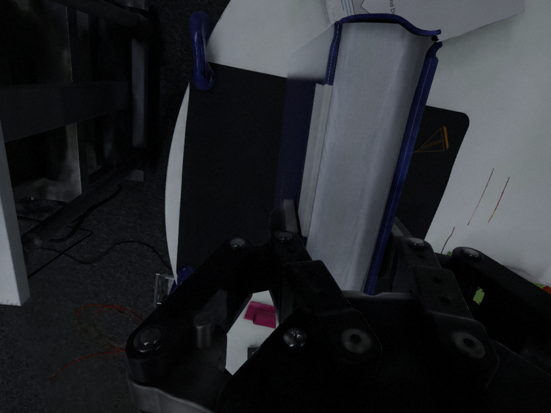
**Relative to where the hand is now, is the blue clamp located at (197, 20) left or right?**
left

**Measured only along the gripper's pointing direction, how far away from the fingertips is the blue clamp located at (197, 20) in millimetres?**
309

**the move, not forward, that aims the claw at pixel (423, 16) in millimetres?**
157 right; 127 up

**Which way is pixel (220, 20) from the fingertips, left or right, and how far in millimetres?**
102 left

**How far away from the fingertips is pixel (198, 123) in millimetres?**
348

**500 millimeters forward along the gripper axis — would that still leave it short of pixel (423, 16)?**
no

